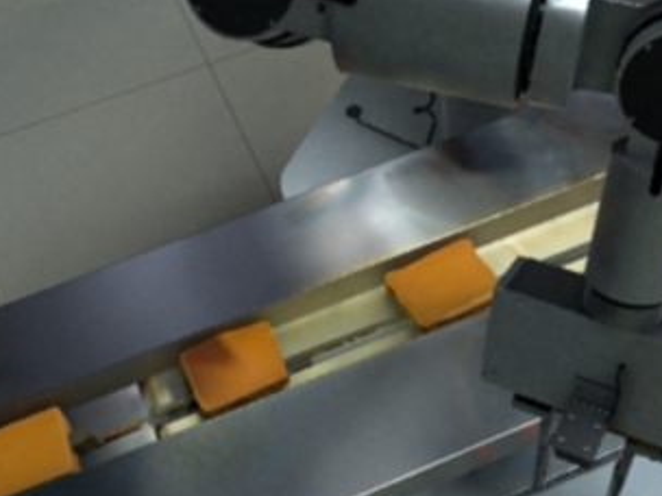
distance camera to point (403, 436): 77 centimetres
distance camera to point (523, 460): 78 centimetres
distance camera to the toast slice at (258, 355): 85 centimetres
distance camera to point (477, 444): 75 centimetres
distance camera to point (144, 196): 209 centimetres
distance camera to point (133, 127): 223 centimetres
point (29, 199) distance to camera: 213 centimetres
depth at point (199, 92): 228 centimetres
